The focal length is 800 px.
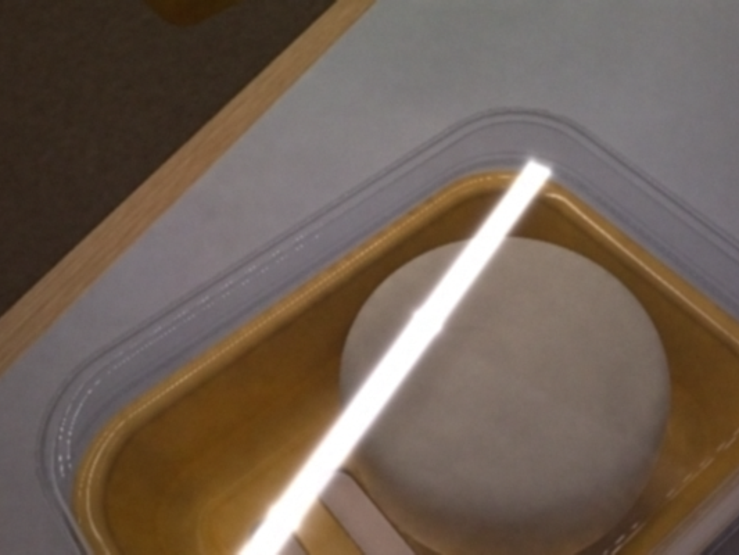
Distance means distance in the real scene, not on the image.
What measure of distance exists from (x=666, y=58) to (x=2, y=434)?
0.224 m

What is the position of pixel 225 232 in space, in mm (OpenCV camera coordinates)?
(-41, -13, 232)

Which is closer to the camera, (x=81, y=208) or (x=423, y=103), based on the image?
(x=423, y=103)

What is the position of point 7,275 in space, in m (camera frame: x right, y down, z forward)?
(-0.444, -0.003, 0.994)

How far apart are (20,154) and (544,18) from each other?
0.997 meters

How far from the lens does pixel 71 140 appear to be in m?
1.118

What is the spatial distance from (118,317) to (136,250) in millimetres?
22

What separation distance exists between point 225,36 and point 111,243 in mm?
1024

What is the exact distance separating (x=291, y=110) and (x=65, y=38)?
112.6 centimetres

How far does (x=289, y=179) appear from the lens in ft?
0.791

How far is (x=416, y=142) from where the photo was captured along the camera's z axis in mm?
246

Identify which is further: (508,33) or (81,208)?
(81,208)

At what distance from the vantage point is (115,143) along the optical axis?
1.109 metres

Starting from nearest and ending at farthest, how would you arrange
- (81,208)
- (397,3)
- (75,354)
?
(75,354)
(397,3)
(81,208)

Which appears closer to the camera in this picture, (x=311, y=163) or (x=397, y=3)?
(x=311, y=163)

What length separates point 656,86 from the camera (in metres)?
0.252

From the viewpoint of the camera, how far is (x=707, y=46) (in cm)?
26.0

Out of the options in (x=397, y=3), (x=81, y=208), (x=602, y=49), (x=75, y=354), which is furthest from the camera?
(x=81, y=208)

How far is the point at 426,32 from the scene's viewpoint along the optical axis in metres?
0.274

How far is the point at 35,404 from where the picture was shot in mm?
205

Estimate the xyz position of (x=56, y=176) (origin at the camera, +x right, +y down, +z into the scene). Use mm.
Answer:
(-419, -134, 1081)

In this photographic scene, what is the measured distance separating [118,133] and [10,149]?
150 mm

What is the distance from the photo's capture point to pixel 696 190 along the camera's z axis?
22.8 centimetres
